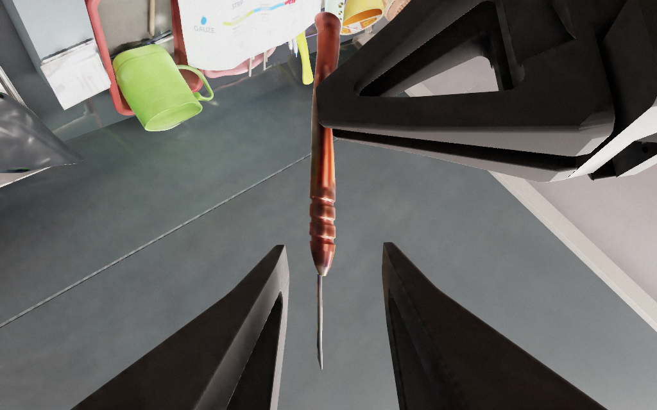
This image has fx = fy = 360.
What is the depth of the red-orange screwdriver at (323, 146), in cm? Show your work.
Real size ≈ 12.2 cm
Edge pixels: (318, 361), (327, 12)
Apparent size = √((327 - 318)² + (361 - 12)²) = 349 px
Distance from the camera = focal length · real size / apparent size = 360 · 12.2 / 349 = 12.6 cm
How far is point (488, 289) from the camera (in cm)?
59.7
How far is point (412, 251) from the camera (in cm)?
59.2
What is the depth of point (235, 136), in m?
0.605
